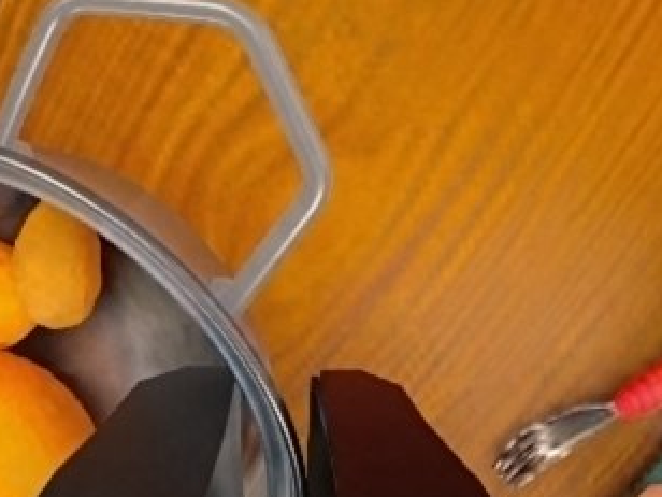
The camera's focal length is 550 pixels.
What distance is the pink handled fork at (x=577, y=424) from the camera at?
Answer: Roughly 0.19 m from the viewpoint.
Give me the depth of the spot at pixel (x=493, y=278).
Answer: Roughly 0.17 m from the viewpoint.
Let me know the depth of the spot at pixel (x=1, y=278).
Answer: Roughly 0.08 m.
